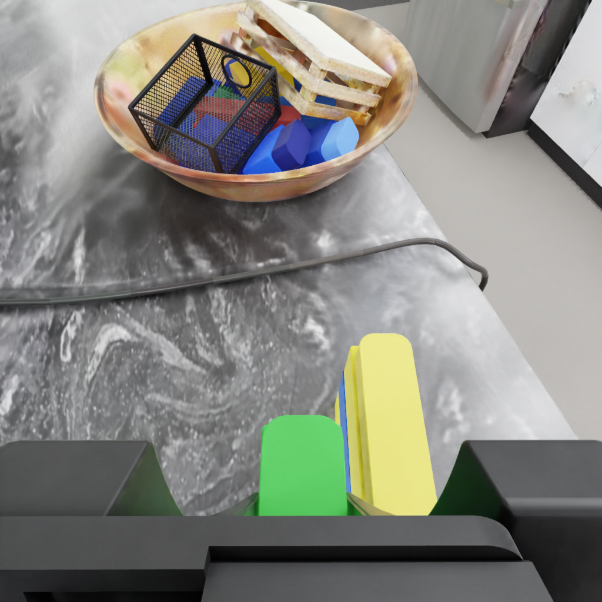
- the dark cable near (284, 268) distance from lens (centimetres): 39.5
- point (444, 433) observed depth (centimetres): 31.6
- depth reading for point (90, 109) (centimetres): 55.0
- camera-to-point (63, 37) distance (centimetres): 65.9
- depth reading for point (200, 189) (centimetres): 40.1
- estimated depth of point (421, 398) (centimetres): 33.1
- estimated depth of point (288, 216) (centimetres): 44.1
